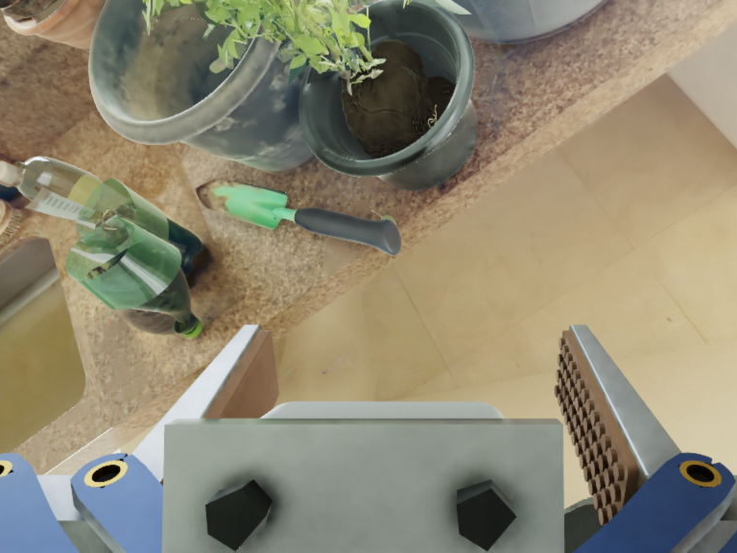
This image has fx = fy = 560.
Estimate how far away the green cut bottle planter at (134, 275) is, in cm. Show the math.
Actual size ≈ 9.6 cm
Edges: (116, 309), (157, 237)
Size in the image = √((157 - 116)² + (309 - 237)²) = 83 px
Depth = focal length × actual size / size in the image = 560 × 9.6 / 83 = 64.8 cm
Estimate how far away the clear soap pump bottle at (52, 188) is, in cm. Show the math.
Actual size ≈ 8.3 cm
Edges: (45, 213), (60, 161)
Size in the image = √((60 - 45)² + (213 - 161)²) = 54 px
Depth = focal length × actual size / size in the image = 560 × 8.3 / 54 = 86.1 cm
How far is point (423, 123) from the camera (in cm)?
64.4
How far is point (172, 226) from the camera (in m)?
0.761
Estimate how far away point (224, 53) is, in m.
0.556
